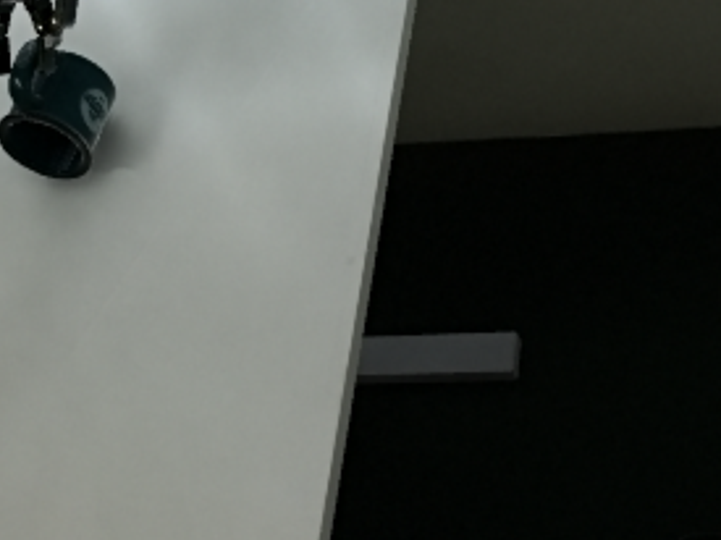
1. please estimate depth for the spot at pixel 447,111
2.32m
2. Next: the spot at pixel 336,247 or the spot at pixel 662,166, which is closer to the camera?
the spot at pixel 336,247
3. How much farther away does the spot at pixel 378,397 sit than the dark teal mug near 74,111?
0.80m
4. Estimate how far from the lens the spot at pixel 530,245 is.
2.41m
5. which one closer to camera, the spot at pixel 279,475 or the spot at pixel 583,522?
the spot at pixel 279,475
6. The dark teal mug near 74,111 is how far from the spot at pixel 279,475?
0.46m
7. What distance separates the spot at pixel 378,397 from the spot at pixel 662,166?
0.55m
